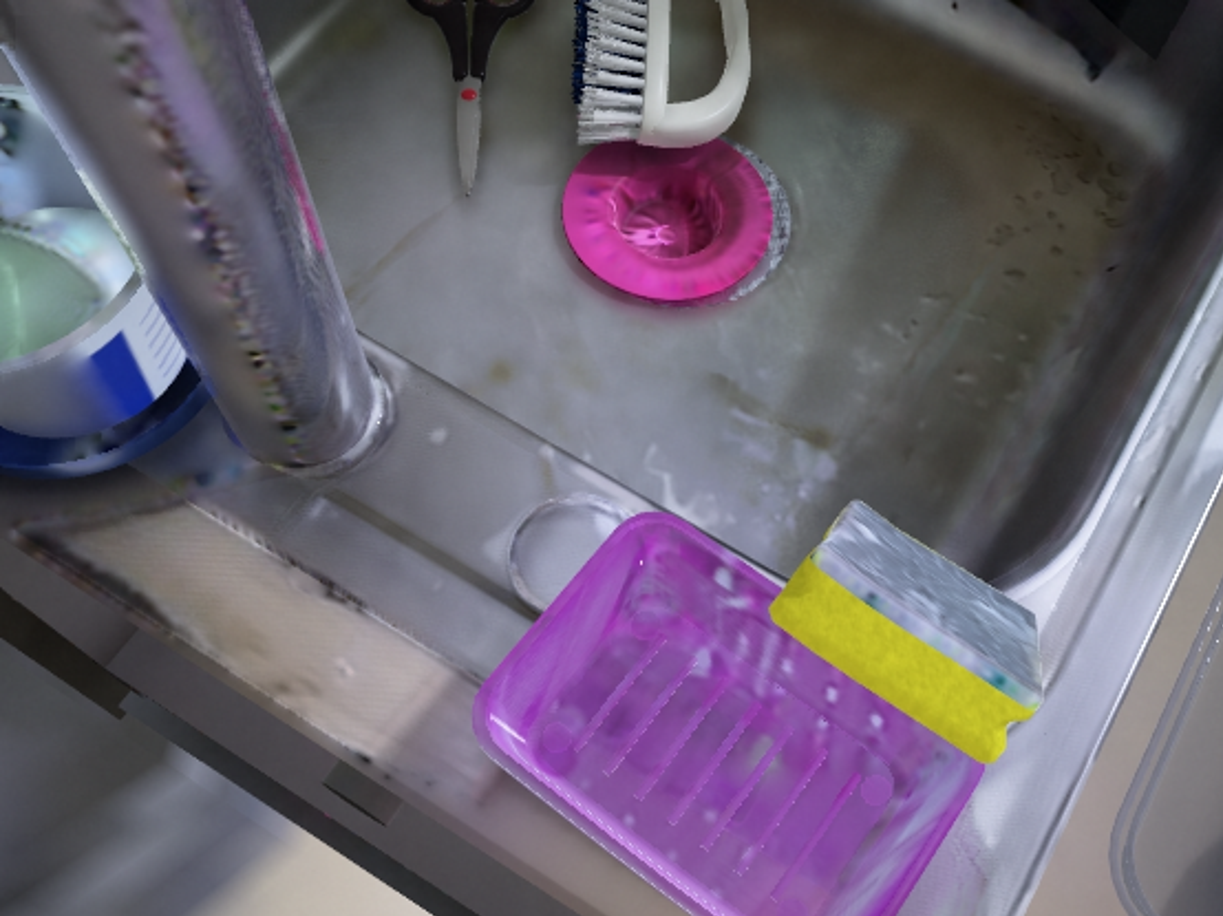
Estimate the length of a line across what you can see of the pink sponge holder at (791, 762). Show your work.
Real span: about 12.4 cm
Edges: (549, 605), (909, 891)
Span in pixels = sqrt((909 - 549)^2 + (891 - 605)^2) = 460 px
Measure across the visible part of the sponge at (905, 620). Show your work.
Real span: about 6.8 cm
Edges: (807, 556), (1038, 708)
Span in pixels = sqrt((1038 - 807)^2 + (708 - 556)^2) = 277 px
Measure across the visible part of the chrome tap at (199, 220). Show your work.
Real span: about 4.8 cm
Edges: (130, 261), (300, 162)
Span in pixels = sqrt((300 - 130)^2 + (261 - 162)^2) = 197 px
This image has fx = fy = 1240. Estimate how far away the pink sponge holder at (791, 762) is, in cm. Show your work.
Depth = focal length * real span / span in pixels = 1240 * 12.4 / 460 = 33.4 cm
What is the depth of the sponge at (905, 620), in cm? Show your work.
Depth = focal length * real span / span in pixels = 1240 * 6.8 / 277 = 30.4 cm
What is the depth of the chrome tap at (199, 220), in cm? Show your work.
Depth = focal length * real span / span in pixels = 1240 * 4.8 / 197 = 30.2 cm
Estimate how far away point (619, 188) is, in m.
0.643
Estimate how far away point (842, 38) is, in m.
0.697
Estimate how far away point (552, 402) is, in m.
0.594
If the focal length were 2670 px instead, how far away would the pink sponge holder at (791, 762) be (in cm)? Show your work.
Depth = focal length * real span / span in pixels = 2670 * 12.4 / 460 = 72.0 cm
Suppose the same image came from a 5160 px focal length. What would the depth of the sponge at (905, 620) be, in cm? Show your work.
Depth = focal length * real span / span in pixels = 5160 * 6.8 / 277 = 126.7 cm
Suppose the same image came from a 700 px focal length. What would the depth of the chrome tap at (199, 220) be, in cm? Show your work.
Depth = focal length * real span / span in pixels = 700 * 4.8 / 197 = 17.1 cm
